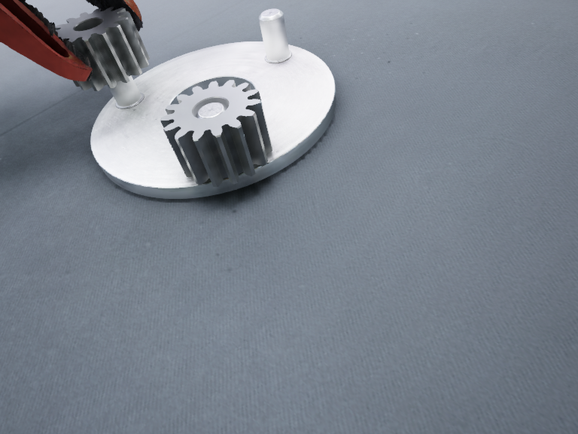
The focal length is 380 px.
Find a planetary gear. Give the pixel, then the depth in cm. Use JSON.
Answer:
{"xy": [214, 149], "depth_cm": 15.4}

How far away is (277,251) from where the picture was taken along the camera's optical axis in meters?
0.15

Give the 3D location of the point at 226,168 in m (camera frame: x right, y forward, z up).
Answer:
(-0.026, 0.156, 0.020)

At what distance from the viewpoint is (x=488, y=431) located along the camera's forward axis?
3.87 inches

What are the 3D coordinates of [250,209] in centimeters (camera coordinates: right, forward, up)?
(-1.6, 16.4, 0.3)

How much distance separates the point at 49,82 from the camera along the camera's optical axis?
0.28 metres

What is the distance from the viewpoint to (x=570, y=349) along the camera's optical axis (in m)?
0.11

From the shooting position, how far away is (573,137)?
0.16 m

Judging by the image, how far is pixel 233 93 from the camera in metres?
0.16

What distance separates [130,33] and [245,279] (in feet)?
0.48

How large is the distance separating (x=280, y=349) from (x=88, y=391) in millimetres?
63

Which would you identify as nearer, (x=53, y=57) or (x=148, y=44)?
(x=53, y=57)

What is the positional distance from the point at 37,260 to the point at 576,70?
0.27m

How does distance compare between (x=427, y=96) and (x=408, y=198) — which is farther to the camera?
(x=427, y=96)

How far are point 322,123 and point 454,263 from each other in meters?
0.09

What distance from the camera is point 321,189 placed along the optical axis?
165 millimetres

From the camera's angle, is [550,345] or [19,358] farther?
[19,358]

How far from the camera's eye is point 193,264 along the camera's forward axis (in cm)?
14.9
